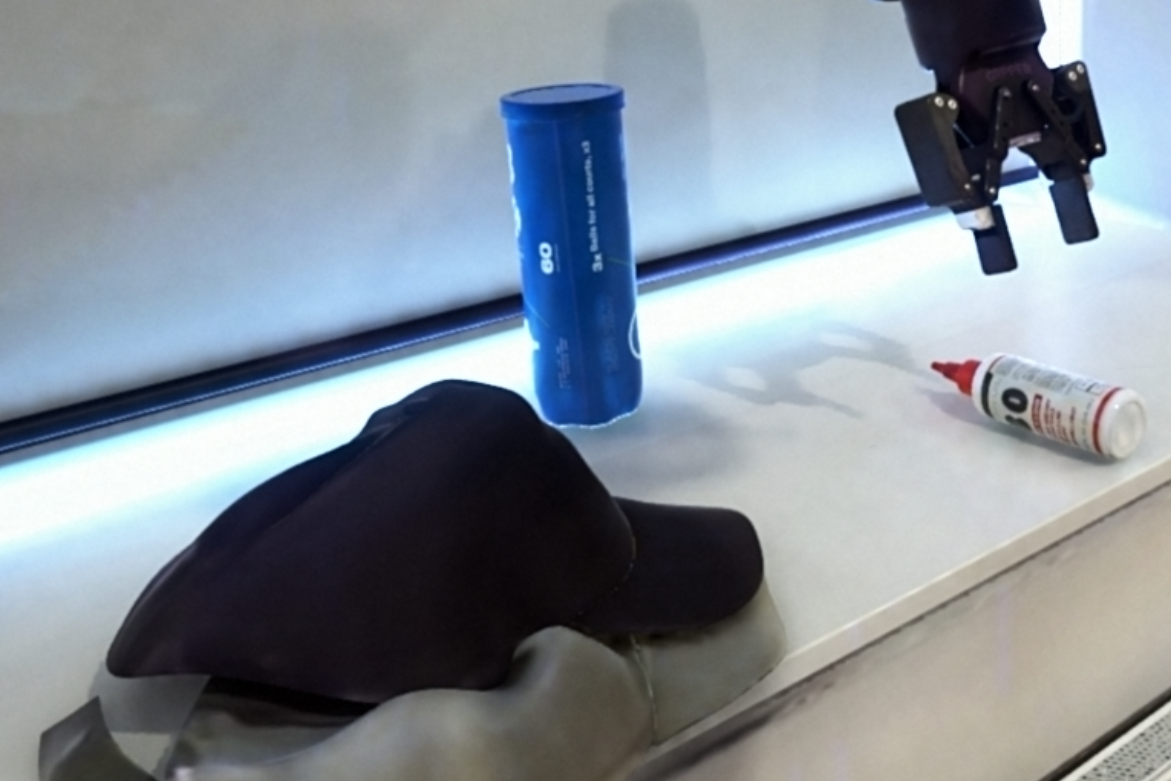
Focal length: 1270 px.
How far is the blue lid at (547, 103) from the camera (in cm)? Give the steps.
Physical size ~ 7.7 cm
Edge pixels: (499, 107), (624, 98)
Apparent size = sqrt((624 - 499)**2 + (107 - 98)**2) = 125 px
Depth = focal length * physical size / apparent size = 1270 * 7.7 / 125 = 78.2 cm
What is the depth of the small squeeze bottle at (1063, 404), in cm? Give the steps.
Physical size ~ 10.5 cm
Edge pixels: (975, 375), (1144, 432)
Apparent size = sqrt((1144 - 975)**2 + (432 - 375)**2) = 178 px
Depth = focal length * physical size / apparent size = 1270 * 10.5 / 178 = 74.9 cm
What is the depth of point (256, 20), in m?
0.789
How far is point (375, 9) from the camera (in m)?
0.834
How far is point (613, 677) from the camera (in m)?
0.497
